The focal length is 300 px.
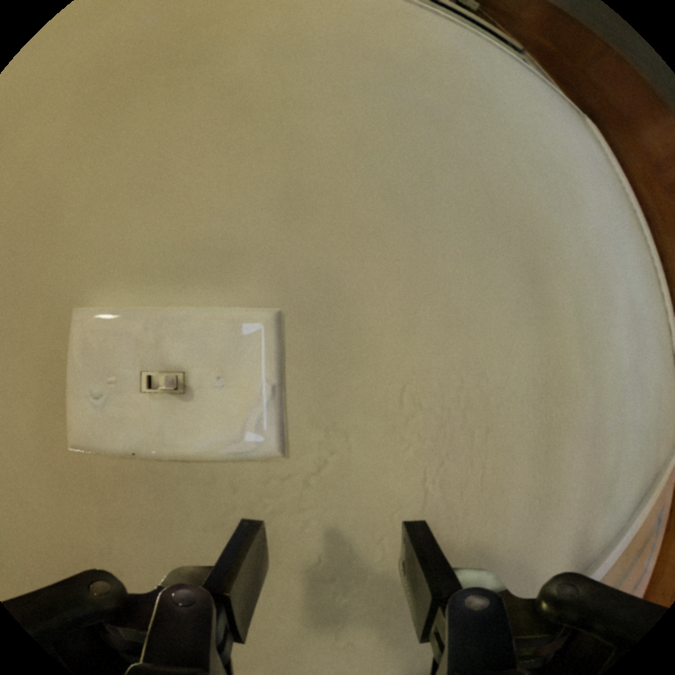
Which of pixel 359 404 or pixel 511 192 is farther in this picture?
pixel 511 192

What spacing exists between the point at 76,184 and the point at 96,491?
206mm

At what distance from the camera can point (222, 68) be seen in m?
0.188

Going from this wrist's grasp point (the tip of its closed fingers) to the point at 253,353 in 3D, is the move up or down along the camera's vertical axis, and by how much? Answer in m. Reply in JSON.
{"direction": "up", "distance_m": 0.060}

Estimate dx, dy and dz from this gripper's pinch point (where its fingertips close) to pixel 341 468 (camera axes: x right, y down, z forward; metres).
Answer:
(0.004, 0.006, 0.074)

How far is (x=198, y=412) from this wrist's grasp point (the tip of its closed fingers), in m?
0.091

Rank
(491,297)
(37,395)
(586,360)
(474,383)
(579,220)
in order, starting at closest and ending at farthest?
1. (37,395)
2. (474,383)
3. (491,297)
4. (586,360)
5. (579,220)

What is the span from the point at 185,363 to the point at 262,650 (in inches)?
7.80

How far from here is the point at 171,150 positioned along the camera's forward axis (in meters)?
0.159

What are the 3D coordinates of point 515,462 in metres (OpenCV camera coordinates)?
(0.143, 0.101, 0.193)

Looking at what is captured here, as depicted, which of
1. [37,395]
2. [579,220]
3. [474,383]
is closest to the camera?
[37,395]

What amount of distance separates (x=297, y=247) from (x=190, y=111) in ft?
0.528

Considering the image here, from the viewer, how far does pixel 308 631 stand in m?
0.124

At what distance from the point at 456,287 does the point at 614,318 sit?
0.344 metres

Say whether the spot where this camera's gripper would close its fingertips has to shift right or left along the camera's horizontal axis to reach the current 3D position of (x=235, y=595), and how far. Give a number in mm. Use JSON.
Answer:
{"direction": "left", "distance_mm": 22}

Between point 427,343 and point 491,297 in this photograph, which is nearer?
point 427,343

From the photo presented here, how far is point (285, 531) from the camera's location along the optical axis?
13.8 centimetres

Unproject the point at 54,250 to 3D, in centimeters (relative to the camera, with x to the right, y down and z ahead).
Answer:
(-18.5, -5.6, 12.3)

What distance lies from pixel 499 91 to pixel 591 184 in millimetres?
278

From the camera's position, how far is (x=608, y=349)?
0.917 ft

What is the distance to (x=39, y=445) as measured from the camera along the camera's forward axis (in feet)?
0.333

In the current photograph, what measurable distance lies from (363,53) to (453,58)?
9.96 inches

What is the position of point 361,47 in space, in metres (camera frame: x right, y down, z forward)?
(0.032, -0.390, 0.258)

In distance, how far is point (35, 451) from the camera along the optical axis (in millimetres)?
99

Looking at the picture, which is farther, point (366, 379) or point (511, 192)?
point (511, 192)

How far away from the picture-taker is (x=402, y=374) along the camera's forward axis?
177 millimetres

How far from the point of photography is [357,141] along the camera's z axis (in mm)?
207
